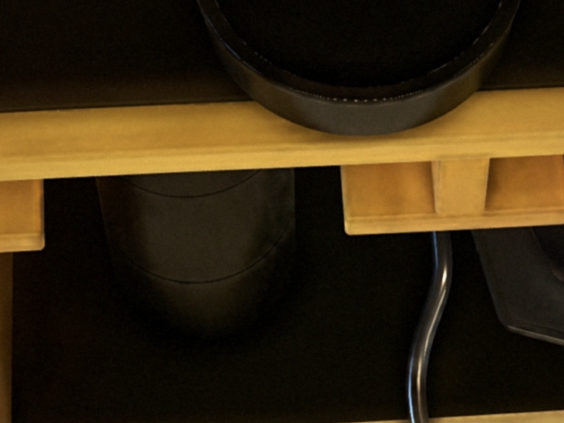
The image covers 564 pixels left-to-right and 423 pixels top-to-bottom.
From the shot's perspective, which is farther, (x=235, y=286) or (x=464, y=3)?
(x=235, y=286)

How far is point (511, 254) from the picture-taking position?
67.5 cm

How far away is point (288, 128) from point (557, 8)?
64mm

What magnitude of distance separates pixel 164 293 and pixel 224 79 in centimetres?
15.4

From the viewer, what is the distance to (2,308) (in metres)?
0.680

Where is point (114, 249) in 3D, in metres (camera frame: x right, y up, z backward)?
(-0.046, -0.010, -0.666)

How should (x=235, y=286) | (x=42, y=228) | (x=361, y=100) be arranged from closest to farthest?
(x=361, y=100) < (x=42, y=228) < (x=235, y=286)

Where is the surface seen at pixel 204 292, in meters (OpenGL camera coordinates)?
(-0.021, -0.022, -0.661)

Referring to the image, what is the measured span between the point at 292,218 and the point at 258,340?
4.6cm

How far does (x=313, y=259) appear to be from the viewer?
705mm

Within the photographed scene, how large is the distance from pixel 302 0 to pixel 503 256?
0.168 m

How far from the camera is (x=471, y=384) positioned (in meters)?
0.687

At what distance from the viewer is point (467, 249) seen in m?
0.705

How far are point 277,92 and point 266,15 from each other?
0.025 metres

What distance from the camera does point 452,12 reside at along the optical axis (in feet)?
1.722

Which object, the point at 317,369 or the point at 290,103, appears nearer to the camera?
the point at 290,103

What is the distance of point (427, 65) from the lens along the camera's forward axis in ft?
1.704

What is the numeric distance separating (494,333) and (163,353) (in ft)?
0.309

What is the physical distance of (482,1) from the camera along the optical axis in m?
0.526

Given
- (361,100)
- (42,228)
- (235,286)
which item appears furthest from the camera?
(235,286)

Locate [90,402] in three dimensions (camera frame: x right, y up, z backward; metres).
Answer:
(-0.054, -0.054, -0.688)

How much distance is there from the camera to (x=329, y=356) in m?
0.692
